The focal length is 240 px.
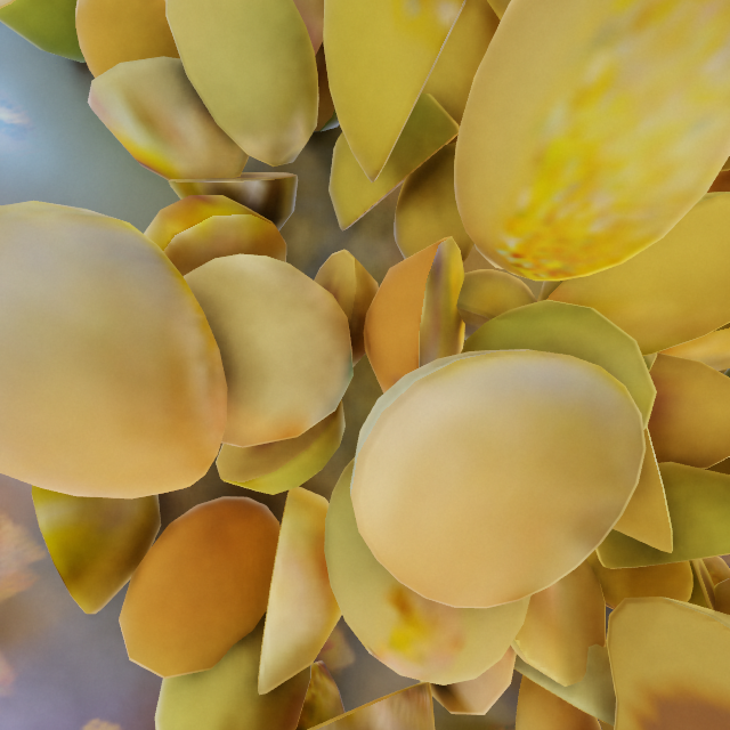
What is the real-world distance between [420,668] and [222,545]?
0.225 feet

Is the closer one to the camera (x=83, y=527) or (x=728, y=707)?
(x=728, y=707)

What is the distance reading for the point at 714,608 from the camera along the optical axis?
0.10 m

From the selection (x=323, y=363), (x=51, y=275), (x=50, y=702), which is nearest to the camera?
(x=51, y=275)

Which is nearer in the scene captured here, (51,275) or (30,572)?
(51,275)

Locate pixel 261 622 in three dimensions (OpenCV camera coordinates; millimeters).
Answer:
(-36, 90, 83)

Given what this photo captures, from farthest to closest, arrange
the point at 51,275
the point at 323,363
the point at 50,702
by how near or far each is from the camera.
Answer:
the point at 50,702, the point at 323,363, the point at 51,275

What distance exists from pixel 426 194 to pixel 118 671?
25.1 centimetres

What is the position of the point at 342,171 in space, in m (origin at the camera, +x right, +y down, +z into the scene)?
(-0.009, -0.079, 0.097)

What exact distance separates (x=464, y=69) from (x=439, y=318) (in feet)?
0.37

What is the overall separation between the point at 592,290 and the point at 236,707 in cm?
16.4

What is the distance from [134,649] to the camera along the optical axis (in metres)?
0.07

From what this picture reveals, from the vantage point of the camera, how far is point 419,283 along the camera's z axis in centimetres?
6.1

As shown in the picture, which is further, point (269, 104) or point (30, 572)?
point (30, 572)

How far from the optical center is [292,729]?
0.08m

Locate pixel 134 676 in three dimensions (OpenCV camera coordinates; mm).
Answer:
(-106, 143, 109)

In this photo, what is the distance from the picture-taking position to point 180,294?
0.139 ft

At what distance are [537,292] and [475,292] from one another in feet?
0.30

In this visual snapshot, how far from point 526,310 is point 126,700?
0.763 feet

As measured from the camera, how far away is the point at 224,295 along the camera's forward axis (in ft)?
0.17

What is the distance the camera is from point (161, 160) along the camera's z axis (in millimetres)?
91

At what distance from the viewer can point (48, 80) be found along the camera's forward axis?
0.14 meters

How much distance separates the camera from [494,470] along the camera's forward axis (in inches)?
1.47
